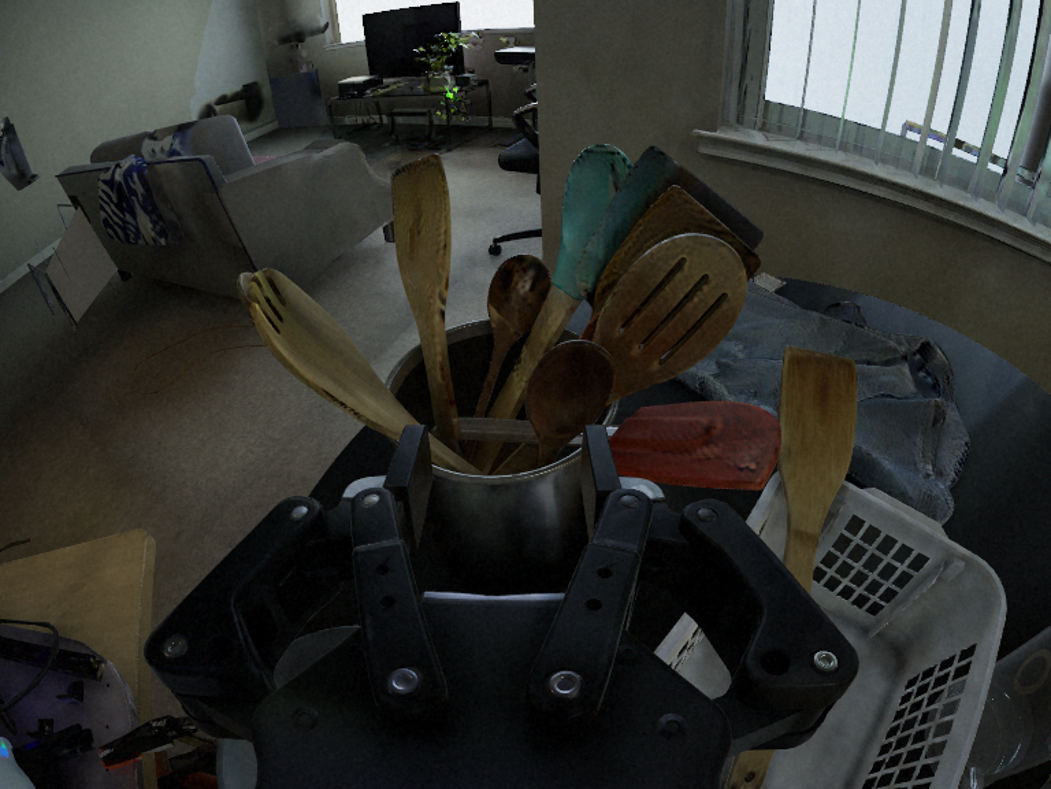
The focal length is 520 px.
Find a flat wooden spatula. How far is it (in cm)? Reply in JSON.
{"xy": [420, 218], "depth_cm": 31.6}
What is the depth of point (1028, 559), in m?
0.334
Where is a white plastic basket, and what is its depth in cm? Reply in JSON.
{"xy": [949, 597], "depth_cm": 26.1}
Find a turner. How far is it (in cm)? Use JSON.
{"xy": [650, 167], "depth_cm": 25.9}
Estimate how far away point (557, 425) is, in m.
0.265
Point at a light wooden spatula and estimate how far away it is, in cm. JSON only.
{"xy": [827, 408], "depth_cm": 30.3}
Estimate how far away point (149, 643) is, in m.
0.077
